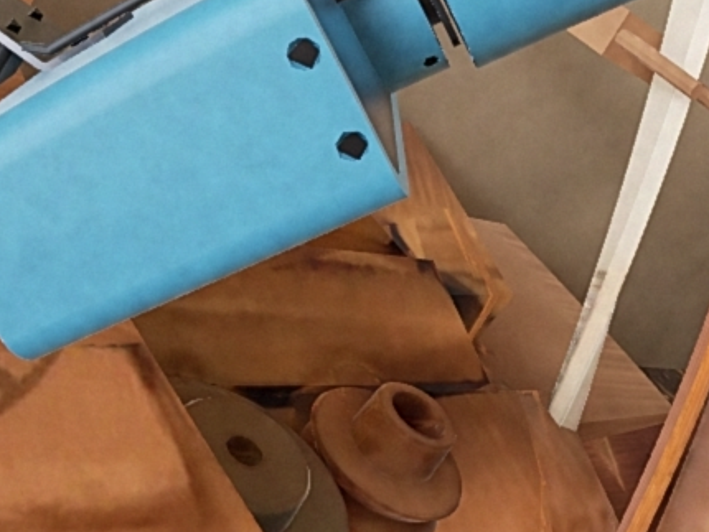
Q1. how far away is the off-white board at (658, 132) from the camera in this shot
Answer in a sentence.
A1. Relative to the camera, the off-white board at (658, 132) sits at a depth of 79.1 cm.

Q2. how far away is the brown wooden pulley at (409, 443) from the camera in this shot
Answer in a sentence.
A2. Relative to the camera, the brown wooden pulley at (409, 443) sits at a depth of 54.6 cm.

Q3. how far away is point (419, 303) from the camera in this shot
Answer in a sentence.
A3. Relative to the camera, point (419, 303) sits at a depth of 81.8 cm.

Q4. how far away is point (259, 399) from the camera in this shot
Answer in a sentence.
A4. Relative to the camera, point (259, 399) sits at a depth of 58.9 cm.

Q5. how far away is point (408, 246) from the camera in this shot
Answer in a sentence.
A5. Relative to the camera, point (408, 246) sits at a depth of 98.2 cm.

